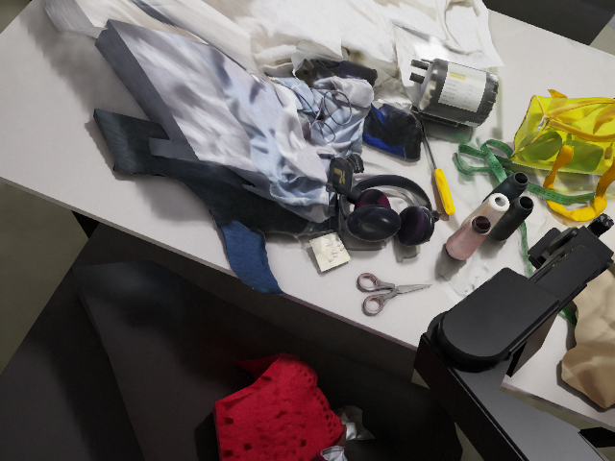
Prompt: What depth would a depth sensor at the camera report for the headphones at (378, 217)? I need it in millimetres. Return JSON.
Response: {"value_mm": 946}

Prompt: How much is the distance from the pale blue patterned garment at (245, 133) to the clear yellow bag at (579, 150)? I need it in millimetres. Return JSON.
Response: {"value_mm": 677}

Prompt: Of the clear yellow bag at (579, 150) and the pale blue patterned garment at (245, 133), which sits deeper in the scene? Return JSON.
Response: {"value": "clear yellow bag"}

